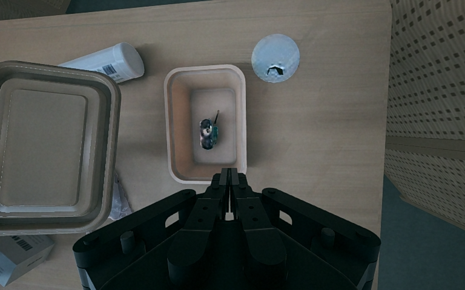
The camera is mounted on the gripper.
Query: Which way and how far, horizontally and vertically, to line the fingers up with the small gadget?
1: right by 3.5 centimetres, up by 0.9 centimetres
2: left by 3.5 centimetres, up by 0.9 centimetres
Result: 2
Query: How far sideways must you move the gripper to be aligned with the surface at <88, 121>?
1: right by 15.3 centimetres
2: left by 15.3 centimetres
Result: 2
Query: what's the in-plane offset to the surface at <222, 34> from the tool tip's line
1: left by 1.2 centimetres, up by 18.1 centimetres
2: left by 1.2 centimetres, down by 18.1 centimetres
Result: 1
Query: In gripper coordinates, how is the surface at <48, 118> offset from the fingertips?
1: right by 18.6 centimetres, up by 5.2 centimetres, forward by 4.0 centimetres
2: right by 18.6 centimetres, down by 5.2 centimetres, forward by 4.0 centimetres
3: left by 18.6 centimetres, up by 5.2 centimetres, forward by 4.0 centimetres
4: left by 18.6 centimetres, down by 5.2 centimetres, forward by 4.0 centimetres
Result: 3
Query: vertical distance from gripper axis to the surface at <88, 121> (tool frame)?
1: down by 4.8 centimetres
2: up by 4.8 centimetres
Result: 2
